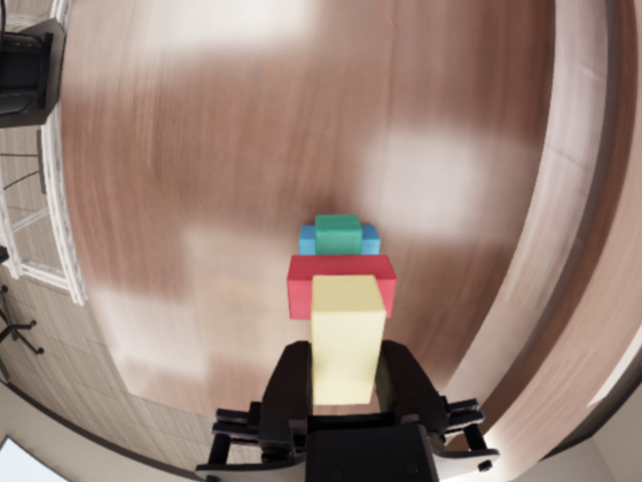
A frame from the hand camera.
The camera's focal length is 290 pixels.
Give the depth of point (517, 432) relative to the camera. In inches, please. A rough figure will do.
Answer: 7
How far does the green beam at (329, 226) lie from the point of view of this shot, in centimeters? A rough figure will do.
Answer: 18
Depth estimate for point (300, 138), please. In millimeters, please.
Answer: 206
